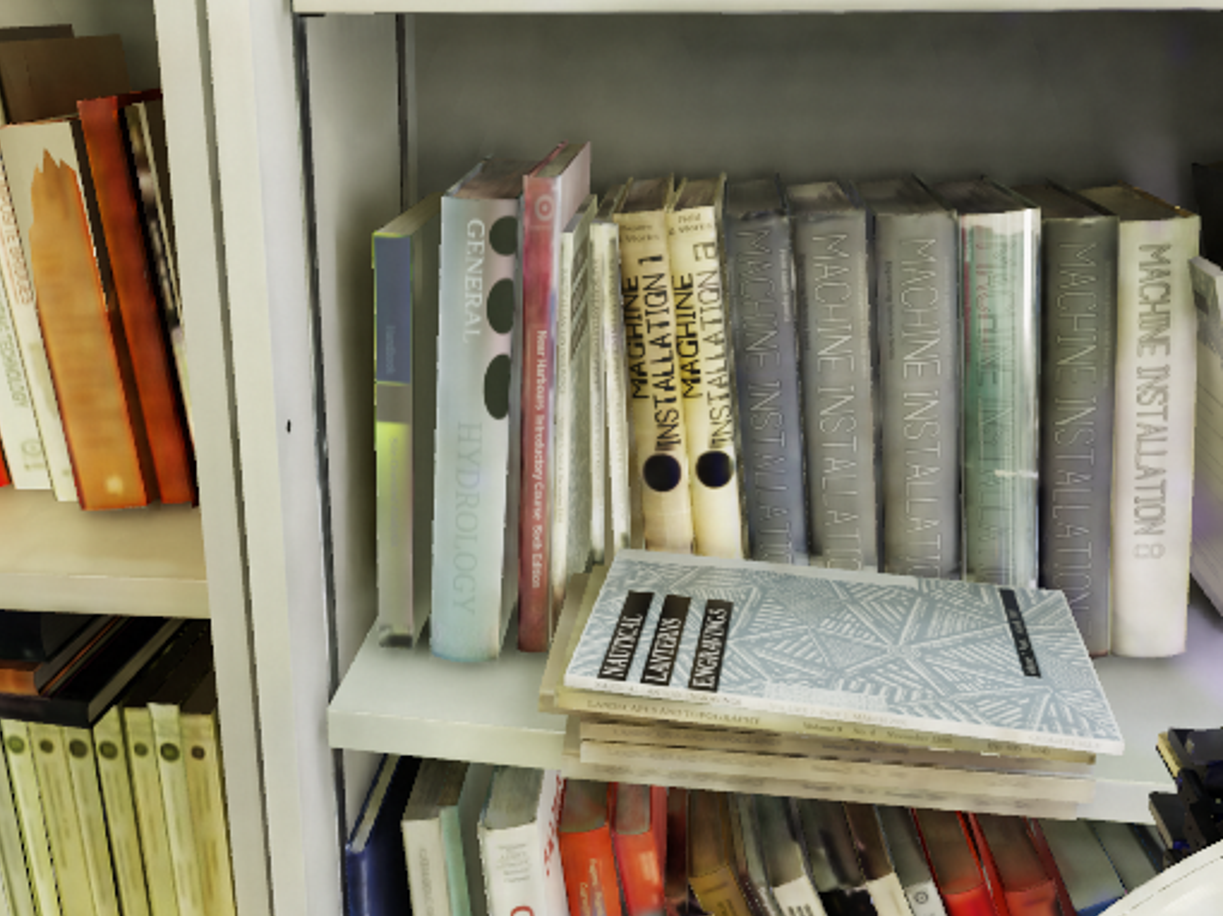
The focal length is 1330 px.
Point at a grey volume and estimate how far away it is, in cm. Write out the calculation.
Pixel: (773, 497)
Edges: (734, 373), (798, 368)
Size in the image = sqrt((798 - 734)**2 + (373 - 368)**2) = 64 px
Physical size ~ 3.6 cm
Distance from the camera = focal length * physical size / size in the image = 1330 * 3.6 / 64 = 74.8 cm
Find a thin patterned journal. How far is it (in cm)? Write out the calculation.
Pixel: (922, 655)
Edges: (592, 611), (1095, 673)
Size in the image = sqrt((1095 - 592)**2 + (673 - 611)**2) = 507 px
Physical size ~ 24.5 cm
Distance from the camera = focal length * physical size / size in the image = 1330 * 24.5 / 507 = 64.3 cm
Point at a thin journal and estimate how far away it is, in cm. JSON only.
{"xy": [617, 701], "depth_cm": 62.8}
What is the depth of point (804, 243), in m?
0.734
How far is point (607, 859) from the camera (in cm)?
88.6
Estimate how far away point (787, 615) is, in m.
0.703
